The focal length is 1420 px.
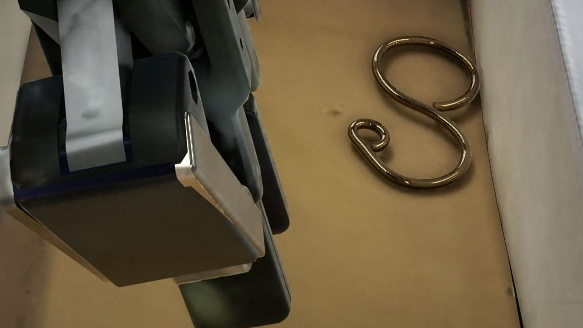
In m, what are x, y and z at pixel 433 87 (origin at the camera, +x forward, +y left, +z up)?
(0.484, -0.048, 0.026)

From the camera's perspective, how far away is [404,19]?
500 mm

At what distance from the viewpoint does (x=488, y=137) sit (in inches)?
18.33

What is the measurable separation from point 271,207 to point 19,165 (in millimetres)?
116

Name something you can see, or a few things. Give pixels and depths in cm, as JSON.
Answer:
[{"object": "metal hook", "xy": [446, 123], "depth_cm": 46.4}]

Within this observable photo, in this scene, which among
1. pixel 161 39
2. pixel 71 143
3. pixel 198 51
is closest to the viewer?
pixel 71 143

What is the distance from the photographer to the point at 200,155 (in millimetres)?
216

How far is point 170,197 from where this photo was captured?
0.722 feet

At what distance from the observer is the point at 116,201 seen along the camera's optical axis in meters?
0.218

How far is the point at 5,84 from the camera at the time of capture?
0.417 metres

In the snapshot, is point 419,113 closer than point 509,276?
No

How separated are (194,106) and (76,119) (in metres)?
0.019

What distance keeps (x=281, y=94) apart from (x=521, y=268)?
0.350 ft

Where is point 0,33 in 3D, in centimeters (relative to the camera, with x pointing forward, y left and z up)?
(41.1, 8.4, 3.8)

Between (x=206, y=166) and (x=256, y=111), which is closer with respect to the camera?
(x=206, y=166)

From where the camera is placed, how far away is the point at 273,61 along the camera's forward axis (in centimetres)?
47.7

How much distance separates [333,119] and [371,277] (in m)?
0.074

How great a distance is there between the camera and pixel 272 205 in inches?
12.76
